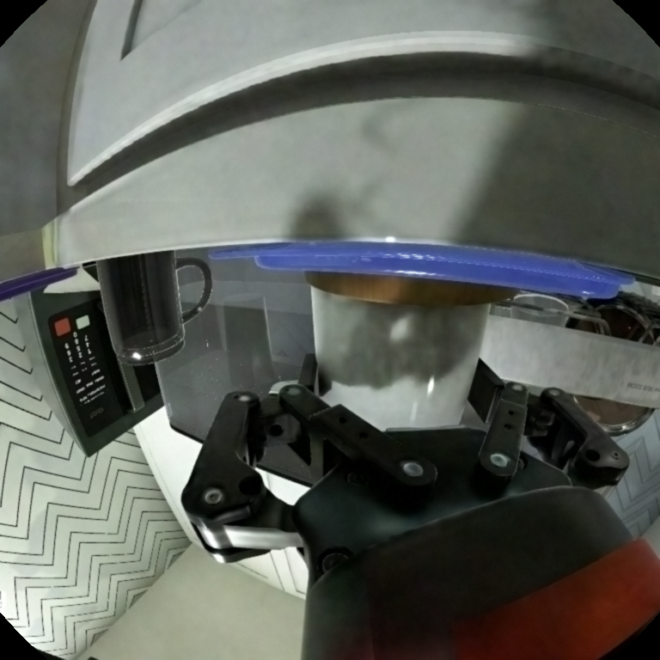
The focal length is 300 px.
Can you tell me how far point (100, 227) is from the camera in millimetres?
109

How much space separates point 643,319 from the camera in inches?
7.88

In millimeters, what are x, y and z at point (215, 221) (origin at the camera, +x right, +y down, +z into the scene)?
(-35, -33, 82)

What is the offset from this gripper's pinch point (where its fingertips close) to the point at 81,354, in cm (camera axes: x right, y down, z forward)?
(-43.6, 2.0, 19.6)

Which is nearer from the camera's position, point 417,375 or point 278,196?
point 278,196

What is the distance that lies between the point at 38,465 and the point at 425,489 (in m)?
1.03

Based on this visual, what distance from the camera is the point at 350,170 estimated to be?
2.49 inches

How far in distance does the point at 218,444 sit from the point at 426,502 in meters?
0.06

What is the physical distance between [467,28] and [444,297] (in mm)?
80

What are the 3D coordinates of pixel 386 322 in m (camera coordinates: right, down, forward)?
(0.019, -0.003, 0.101)

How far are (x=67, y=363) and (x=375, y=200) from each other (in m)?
0.51

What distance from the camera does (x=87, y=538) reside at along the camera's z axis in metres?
0.60

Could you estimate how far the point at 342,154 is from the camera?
0.205 feet

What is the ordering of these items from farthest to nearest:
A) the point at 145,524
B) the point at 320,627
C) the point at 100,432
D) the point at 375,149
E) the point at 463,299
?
1. the point at 145,524
2. the point at 100,432
3. the point at 463,299
4. the point at 375,149
5. the point at 320,627

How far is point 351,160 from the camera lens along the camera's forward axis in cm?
6.2

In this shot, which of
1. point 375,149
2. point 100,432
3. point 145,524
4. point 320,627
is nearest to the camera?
point 320,627

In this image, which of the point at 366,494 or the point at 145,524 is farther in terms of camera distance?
the point at 145,524

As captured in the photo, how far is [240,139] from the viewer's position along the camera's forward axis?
0.231 ft

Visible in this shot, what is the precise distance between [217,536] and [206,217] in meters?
0.09

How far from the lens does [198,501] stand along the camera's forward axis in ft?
0.20

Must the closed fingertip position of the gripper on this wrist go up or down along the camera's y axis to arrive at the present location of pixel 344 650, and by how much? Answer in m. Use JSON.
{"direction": "down", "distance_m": 0.025}

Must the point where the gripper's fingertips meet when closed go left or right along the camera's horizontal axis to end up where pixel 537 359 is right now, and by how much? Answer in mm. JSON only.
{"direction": "right", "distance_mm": 157}

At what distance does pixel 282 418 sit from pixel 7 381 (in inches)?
34.82

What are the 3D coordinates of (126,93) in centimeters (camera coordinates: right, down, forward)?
(-10.0, -11.7, 9.0)

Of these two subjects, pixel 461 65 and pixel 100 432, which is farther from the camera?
pixel 100 432

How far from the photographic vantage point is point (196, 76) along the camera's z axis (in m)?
0.08

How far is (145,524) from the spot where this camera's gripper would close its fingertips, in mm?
1291
